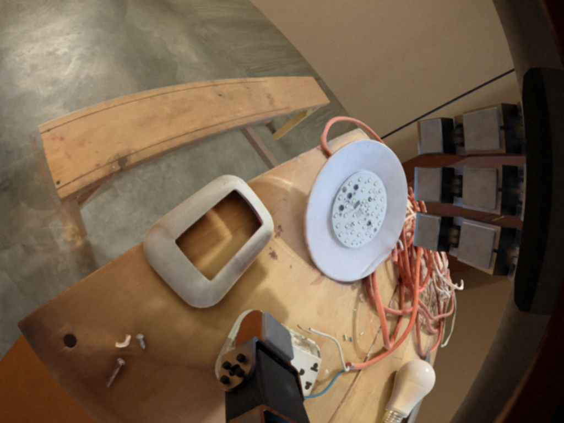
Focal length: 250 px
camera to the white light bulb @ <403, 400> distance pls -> 221mm
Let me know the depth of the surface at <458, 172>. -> 154mm
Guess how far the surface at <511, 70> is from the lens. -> 824mm
